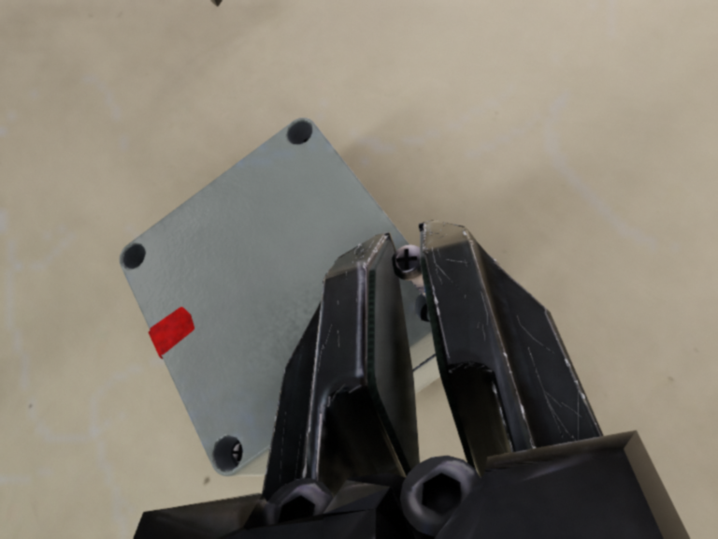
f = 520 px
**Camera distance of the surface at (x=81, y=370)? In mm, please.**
222 mm

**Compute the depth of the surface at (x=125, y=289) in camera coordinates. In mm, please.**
229 mm

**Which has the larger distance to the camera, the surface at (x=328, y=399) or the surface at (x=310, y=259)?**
the surface at (x=310, y=259)

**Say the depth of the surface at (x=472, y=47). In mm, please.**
221 mm

